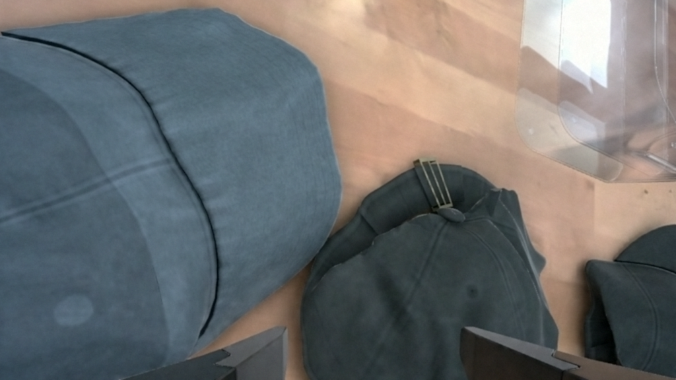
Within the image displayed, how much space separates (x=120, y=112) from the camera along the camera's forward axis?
0.155 meters

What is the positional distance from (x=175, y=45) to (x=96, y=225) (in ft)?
0.309

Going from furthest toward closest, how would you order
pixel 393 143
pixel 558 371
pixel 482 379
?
1. pixel 393 143
2. pixel 482 379
3. pixel 558 371

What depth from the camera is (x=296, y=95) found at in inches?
7.64

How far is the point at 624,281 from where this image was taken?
1.065ft

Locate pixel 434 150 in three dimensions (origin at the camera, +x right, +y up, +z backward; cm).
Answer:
(6.6, 2.7, -28.0)

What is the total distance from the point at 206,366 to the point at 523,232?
0.234 meters

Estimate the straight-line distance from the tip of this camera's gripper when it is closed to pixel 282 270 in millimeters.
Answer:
82

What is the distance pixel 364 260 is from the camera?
0.208m

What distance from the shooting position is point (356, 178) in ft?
0.818

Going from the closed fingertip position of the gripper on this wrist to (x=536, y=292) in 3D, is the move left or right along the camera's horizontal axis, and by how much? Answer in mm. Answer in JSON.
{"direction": "right", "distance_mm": 94}

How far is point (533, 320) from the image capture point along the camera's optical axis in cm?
21.1

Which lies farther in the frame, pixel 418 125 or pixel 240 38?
pixel 418 125

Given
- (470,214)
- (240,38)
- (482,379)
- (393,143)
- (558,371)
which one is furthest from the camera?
(393,143)

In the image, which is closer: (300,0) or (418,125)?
(300,0)

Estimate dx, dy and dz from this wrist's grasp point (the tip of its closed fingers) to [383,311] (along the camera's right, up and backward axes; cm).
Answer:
(1.1, -1.3, -6.9)

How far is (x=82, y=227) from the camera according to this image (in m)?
0.135

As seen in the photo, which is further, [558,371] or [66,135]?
[66,135]

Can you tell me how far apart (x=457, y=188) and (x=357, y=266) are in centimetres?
10.4

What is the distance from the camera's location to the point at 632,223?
38.0cm

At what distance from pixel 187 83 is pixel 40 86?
5.2cm

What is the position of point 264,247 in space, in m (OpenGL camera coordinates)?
(-0.033, -0.026, -0.184)

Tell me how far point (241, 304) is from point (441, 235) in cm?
10.8

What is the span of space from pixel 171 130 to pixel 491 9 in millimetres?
277

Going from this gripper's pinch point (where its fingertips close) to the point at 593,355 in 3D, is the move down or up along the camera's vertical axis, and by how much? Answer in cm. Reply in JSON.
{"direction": "down", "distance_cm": 8.3}

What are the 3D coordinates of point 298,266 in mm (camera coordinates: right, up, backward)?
(-21, -40, -215)

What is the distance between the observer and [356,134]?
0.831ft
